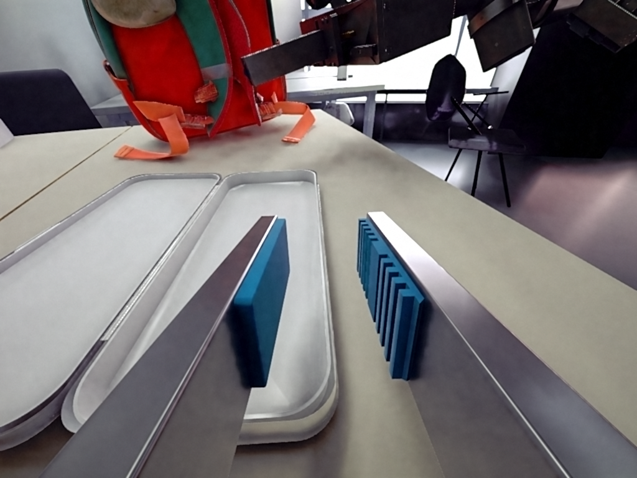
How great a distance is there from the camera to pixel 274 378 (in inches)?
3.50

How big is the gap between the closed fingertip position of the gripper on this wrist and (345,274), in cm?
6.0

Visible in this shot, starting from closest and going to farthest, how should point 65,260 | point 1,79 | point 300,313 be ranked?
point 300,313 → point 65,260 → point 1,79

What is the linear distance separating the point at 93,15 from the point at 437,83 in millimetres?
1454

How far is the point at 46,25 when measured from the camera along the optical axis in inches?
33.96

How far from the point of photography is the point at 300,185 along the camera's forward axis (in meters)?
0.228

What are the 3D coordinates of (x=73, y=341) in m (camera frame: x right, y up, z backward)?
(-0.102, -0.042, -0.096)

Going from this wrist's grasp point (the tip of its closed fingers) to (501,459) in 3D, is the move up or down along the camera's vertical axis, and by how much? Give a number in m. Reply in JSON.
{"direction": "down", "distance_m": 0.019}

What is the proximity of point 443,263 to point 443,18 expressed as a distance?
0.217m

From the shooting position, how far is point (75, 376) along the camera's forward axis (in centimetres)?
7.8

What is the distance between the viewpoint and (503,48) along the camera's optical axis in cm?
27.4

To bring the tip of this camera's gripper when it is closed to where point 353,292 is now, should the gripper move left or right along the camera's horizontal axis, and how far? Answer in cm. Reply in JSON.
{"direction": "right", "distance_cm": 1.8}

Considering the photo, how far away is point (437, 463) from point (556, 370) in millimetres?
65

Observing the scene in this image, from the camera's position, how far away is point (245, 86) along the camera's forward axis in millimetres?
332

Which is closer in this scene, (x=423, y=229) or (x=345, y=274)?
(x=345, y=274)

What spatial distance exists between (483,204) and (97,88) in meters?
1.632

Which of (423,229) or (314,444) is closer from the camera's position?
(314,444)

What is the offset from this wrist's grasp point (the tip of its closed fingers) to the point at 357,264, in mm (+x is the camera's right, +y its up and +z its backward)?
(13, -7, 0)

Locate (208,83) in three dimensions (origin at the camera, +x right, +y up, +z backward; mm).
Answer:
(-150, 212, -315)

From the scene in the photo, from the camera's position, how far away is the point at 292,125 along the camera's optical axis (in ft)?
1.445

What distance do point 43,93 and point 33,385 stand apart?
982 mm

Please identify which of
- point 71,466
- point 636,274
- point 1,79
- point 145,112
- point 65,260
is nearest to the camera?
point 71,466

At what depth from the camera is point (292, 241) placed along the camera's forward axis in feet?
0.517

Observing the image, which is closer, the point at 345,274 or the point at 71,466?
the point at 71,466

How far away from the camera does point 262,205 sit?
20.0 centimetres

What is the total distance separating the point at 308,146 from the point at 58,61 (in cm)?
124.4

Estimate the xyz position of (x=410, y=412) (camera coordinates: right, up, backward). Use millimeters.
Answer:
(34, -64, -85)
